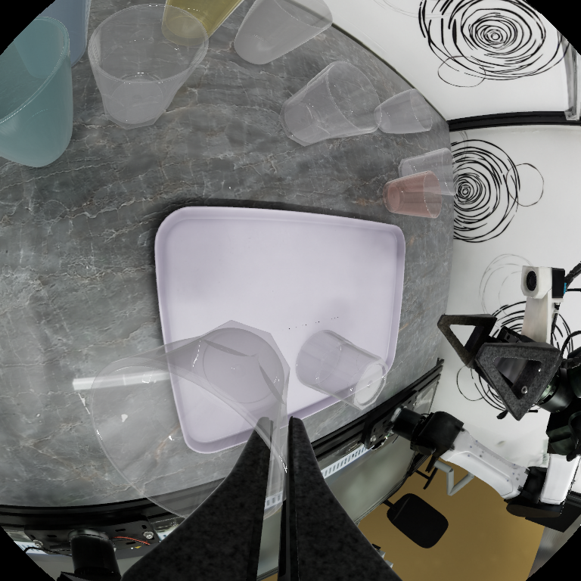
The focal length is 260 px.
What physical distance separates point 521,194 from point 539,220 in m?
0.085

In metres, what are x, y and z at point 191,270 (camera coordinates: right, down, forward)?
(-0.091, -0.019, 0.226)

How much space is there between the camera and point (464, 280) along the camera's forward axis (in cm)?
62.6

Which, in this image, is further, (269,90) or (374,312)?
(374,312)

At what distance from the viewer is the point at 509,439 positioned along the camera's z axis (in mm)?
469

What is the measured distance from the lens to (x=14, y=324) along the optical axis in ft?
0.429

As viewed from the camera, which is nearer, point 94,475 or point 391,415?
point 94,475

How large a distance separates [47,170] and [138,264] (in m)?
0.126

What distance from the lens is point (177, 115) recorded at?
189 millimetres

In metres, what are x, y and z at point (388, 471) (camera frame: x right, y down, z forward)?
(0.306, 0.566, 0.625)

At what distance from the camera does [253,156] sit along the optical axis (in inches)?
9.62

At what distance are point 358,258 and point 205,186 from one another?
0.231m

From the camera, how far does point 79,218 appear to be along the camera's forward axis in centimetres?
16.0

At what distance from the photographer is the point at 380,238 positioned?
382 millimetres

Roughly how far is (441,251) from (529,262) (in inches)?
10.50

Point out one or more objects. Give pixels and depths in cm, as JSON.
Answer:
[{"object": "clear glass", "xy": [162, 49], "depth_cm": 12.8}, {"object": "red glass", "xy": [396, 192], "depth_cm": 35.1}]

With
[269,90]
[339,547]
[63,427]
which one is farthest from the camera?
[269,90]

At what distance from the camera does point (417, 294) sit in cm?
49.5
